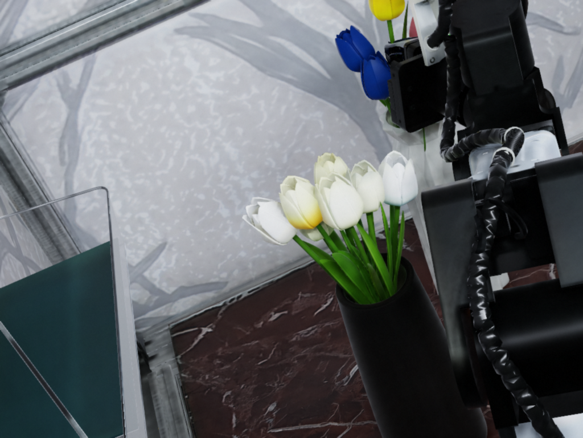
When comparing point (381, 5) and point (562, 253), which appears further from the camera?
point (381, 5)

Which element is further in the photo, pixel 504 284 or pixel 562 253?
pixel 504 284

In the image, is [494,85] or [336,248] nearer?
[494,85]

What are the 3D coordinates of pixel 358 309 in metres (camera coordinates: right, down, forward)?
(0.056, 0.074, 0.858)

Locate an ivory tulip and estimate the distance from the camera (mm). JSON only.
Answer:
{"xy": [341, 205], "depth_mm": 806}

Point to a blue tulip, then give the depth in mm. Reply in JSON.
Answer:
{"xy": [356, 51], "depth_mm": 986}

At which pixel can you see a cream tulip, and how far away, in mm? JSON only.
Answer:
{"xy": [292, 201], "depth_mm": 811}

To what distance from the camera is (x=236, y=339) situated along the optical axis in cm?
121.9

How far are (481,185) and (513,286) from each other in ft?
1.841

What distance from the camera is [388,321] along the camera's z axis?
2.820 ft

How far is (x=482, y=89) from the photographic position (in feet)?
2.595

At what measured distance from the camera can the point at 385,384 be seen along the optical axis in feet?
2.956

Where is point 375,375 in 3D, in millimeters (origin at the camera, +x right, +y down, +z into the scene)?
(72, 135, 900)

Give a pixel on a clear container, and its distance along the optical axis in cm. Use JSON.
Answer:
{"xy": [38, 236], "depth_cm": 80.9}

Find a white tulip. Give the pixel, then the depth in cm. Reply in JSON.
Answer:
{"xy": [267, 222], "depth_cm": 82.0}

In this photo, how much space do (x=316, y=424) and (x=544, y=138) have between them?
0.466 metres

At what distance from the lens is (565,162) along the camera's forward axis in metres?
0.560

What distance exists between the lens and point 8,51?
42.18 inches

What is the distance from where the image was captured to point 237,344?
1.211 metres

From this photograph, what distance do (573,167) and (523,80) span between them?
0.249 meters

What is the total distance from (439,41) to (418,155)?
0.795ft

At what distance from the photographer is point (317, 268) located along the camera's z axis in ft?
4.151
